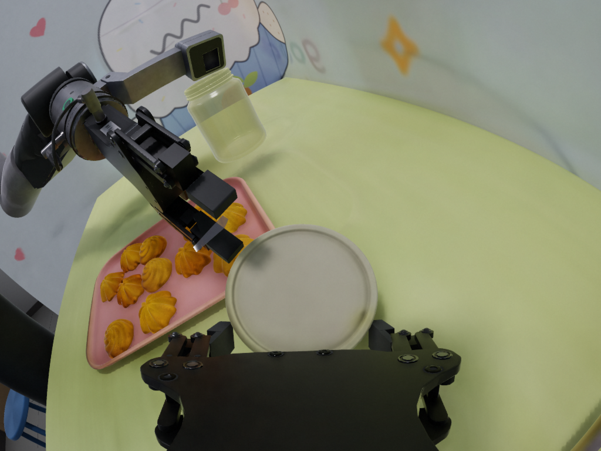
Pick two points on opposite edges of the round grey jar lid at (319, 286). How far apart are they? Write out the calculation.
Physical span: about 7.8 cm
Edges: (225, 289), (377, 285)
Span in the image = sqrt((377 - 225)^2 + (289 - 285)^2) = 152 px
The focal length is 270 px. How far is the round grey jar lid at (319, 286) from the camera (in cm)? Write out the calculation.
Depth = focal length * physical span / span in the image = 270 * 7.8 / 152 = 13.9 cm
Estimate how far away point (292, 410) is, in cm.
4.5
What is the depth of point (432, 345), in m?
0.086
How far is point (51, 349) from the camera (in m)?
0.265
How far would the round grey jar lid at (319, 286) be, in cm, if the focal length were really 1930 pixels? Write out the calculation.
Depth = focal length * physical span / span in the image = 1930 * 7.8 / 152 = 99.0 cm
